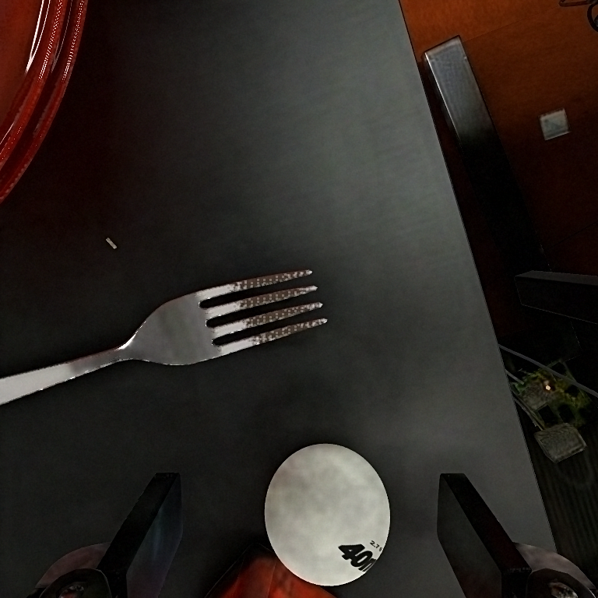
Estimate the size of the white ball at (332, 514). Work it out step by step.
Physical size ≈ 3.8 cm
Edges: (264, 514), (390, 514)
Size in pixels = 390 - 264 = 126 px
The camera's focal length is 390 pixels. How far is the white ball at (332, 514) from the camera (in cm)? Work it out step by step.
Depth = focal length * physical size / size in pixels = 390 * 3.8 / 126 = 11.8 cm
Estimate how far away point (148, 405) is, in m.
0.147
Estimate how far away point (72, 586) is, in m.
0.075
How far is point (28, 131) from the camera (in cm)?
8.7
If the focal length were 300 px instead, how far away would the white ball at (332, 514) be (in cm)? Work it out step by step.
Depth = focal length * physical size / size in pixels = 300 * 3.8 / 126 = 9.0 cm
